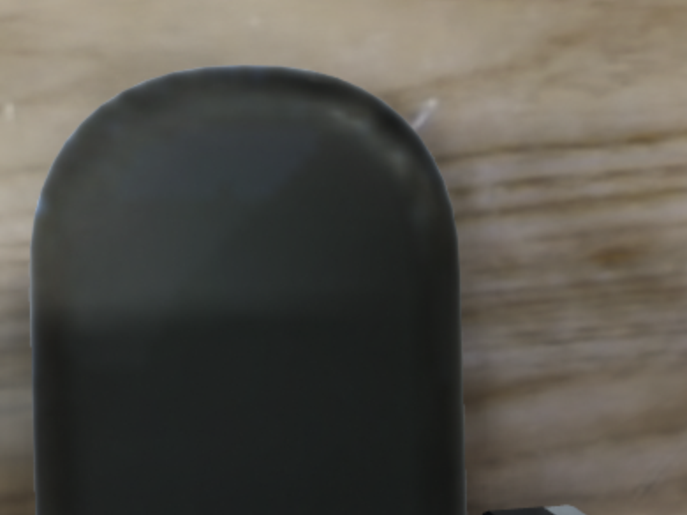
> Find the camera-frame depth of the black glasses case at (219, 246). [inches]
roughly 2.4 in
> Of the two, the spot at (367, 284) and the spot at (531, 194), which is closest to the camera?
the spot at (367, 284)
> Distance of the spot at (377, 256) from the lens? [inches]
roughly 2.5 in
